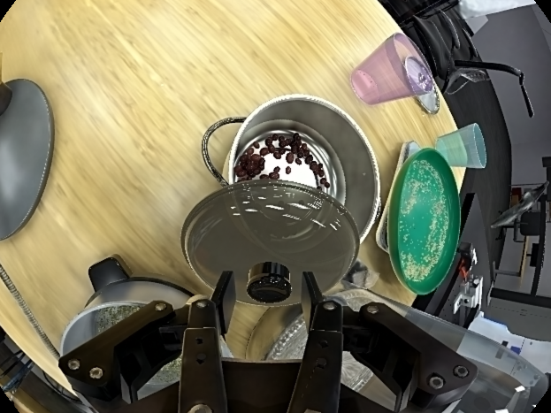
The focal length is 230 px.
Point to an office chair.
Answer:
[434, 53]

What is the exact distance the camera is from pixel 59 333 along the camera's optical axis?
113mm

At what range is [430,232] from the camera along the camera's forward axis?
0.263 meters

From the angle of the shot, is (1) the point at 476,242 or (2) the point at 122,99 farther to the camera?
(1) the point at 476,242

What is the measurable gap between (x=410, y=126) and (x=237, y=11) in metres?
0.285

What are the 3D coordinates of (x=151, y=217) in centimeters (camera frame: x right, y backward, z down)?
(-9.5, -15.6, 0.9)

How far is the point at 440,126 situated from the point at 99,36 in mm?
534

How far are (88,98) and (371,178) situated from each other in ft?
0.820

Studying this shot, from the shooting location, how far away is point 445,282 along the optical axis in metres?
0.350

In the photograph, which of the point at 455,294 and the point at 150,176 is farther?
the point at 455,294

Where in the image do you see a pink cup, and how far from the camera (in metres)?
(384, 65), 0.180 metres

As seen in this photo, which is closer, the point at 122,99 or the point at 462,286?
the point at 122,99

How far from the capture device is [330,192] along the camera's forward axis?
0.215 meters

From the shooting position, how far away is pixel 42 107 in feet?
0.340

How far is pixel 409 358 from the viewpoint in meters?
0.057

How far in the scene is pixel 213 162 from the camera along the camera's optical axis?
17.6 cm

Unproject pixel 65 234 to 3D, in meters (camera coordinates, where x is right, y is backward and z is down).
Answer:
(-0.167, -0.124, 0.023)

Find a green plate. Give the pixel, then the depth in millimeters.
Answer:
(447,248), 274 millimeters

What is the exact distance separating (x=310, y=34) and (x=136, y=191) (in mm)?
255

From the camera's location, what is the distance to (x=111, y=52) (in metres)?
0.133

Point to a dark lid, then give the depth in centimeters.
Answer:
(263, 254), 12.7 centimeters

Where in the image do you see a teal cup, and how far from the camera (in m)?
(456,145), 0.277 m
